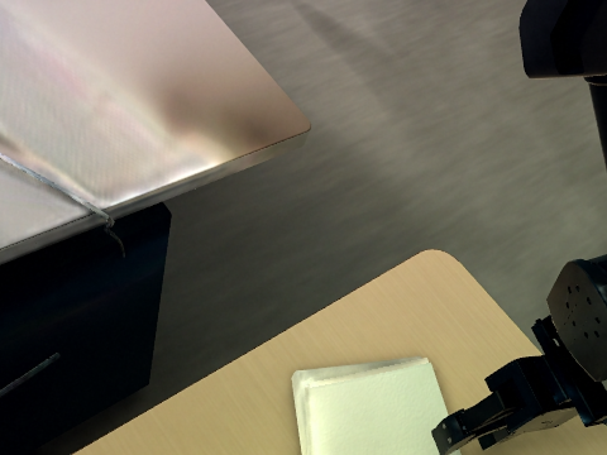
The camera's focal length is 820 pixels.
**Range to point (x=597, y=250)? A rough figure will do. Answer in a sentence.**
I'd say 206 cm.

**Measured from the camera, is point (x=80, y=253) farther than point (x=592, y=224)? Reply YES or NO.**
NO

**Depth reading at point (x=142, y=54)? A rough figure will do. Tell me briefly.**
Looks like 102 cm.

